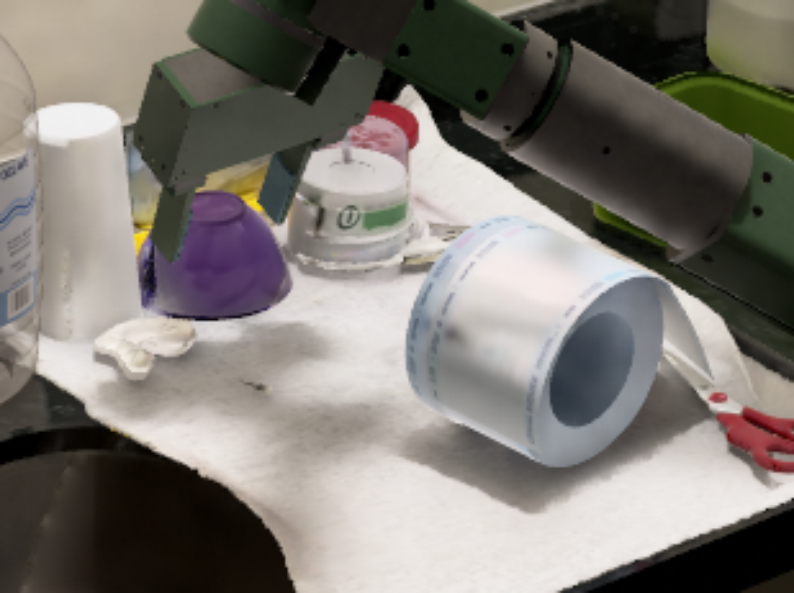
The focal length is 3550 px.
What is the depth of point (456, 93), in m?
1.763
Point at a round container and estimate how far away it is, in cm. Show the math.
Pixel: (379, 219)
Edge pixels: (370, 193), (374, 271)
Apparent size = √((374 − 370)² + (271 − 193)²) = 78 px
True size ≈ 5.4 cm
Distance from the camera = focal length × true size / apparent size = 3550 × 5.4 / 78 = 245.8 cm
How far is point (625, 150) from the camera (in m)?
1.788
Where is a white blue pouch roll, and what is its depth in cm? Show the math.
Pixel: (507, 324)
Edge pixels: (421, 286), (647, 392)
Apparent size = √((647 − 421)² + (392 − 286)²) = 250 px
True size ≈ 16.2 cm
Distance from the camera = focal length × true size / apparent size = 3550 × 16.2 / 250 = 230.0 cm
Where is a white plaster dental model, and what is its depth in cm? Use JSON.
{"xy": [137, 340], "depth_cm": 232.4}
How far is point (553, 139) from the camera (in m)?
1.781
